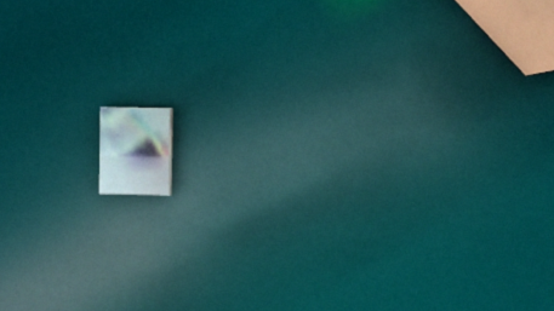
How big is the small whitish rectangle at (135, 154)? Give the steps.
Physical span: about 3.4 cm
Edges: (135, 194), (136, 107)
Span in pixels = sqrt((136 - 135)^2 + (194 - 107)^2) = 87 px
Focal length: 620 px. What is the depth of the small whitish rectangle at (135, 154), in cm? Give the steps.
Distance = focal length * physical span / span in pixels = 620 * 3.4 / 87 = 24.2 cm
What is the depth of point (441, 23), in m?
0.24
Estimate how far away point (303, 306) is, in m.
0.24
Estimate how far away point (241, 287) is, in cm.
24.2
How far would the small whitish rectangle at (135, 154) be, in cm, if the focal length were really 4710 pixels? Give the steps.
Distance = focal length * physical span / span in pixels = 4710 * 3.4 / 87 = 184.1 cm
